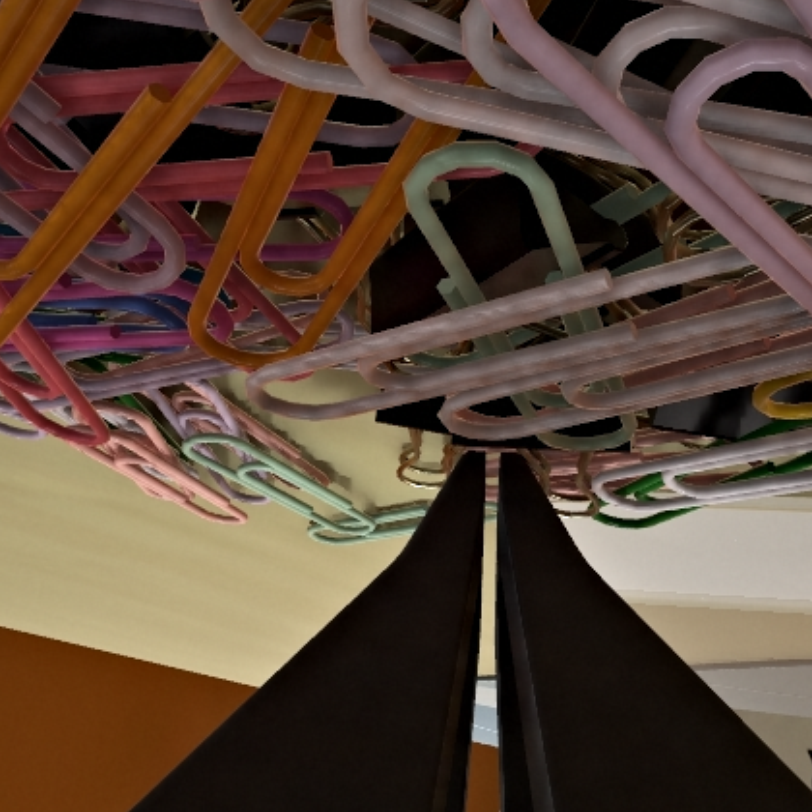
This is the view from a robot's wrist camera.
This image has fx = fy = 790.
sideways and up-down TCP shift to point x=343, y=395 (inches; count right and down as positive): -0.9, -0.5
point x=410, y=530 relative to gripper (inches; use signs: + is right and down and forward): -0.6, +1.5, +1.0
